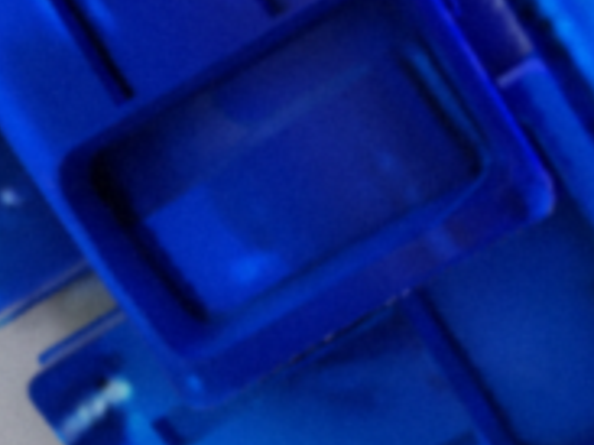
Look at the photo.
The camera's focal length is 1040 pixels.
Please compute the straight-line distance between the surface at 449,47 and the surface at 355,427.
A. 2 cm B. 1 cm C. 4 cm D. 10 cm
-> D.
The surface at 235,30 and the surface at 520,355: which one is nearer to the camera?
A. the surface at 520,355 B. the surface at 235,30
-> B.
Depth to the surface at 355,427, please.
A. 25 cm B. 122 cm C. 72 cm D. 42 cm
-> A.
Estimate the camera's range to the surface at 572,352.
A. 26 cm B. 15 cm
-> A.
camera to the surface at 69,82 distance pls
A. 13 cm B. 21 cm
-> B.
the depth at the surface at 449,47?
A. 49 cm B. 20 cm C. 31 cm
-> B.
